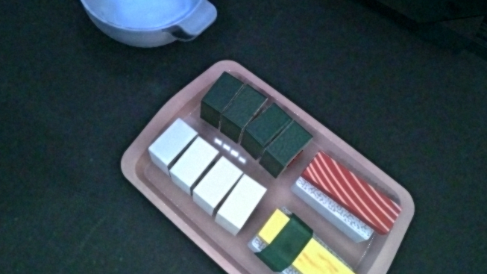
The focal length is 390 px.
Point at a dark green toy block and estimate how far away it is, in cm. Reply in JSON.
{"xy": [294, 144], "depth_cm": 31.6}
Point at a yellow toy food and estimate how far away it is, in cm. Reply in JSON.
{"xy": [321, 268], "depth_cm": 28.2}
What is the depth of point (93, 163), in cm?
34.2
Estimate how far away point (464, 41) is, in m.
0.373
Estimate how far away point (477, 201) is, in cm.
34.6
